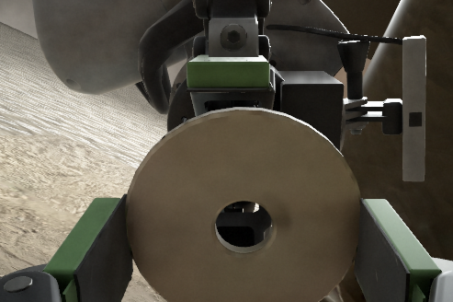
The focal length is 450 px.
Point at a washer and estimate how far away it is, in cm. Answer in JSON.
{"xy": [185, 256], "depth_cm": 11.9}
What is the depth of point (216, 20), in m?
0.149
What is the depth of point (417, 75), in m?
0.246
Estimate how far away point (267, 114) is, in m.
0.107
